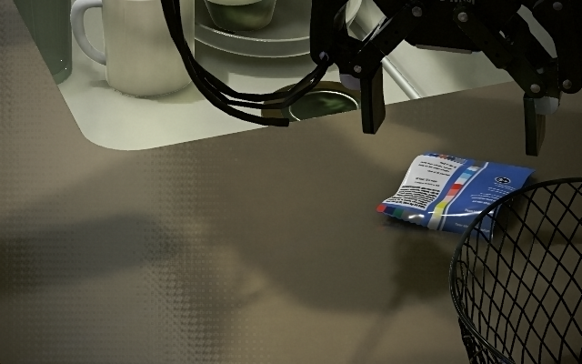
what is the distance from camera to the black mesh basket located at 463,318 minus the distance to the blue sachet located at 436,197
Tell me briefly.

My estimate is -27.8 cm.

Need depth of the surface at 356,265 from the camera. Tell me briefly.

About 105.5 cm from the camera.

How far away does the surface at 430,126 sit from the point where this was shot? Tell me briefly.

It's 118.8 cm away.

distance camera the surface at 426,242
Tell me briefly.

I'd say 107.4 cm.

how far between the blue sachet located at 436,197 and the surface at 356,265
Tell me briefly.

I'd say 7.7 cm.

